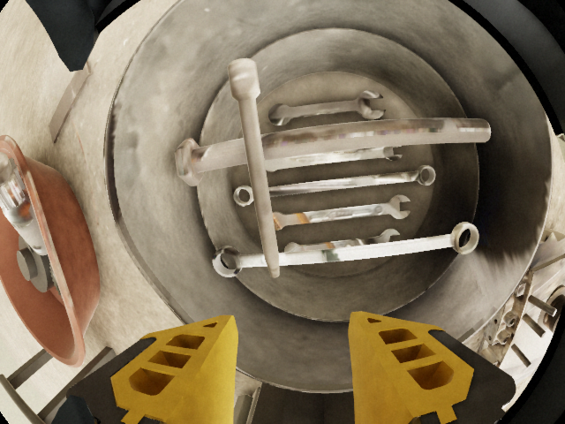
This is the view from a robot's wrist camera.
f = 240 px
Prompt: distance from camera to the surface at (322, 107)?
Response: Roughly 23.8cm.

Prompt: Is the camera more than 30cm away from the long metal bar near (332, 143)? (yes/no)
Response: no

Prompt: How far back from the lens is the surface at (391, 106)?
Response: Around 23.2cm.

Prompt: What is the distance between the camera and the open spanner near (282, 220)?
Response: 26.9cm, roughly.

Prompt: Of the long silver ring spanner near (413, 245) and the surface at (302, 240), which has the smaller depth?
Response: the long silver ring spanner near (413, 245)

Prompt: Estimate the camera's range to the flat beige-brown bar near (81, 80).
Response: Looks like 27.2cm.

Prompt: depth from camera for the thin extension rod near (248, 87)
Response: I'd estimate 14.5cm.

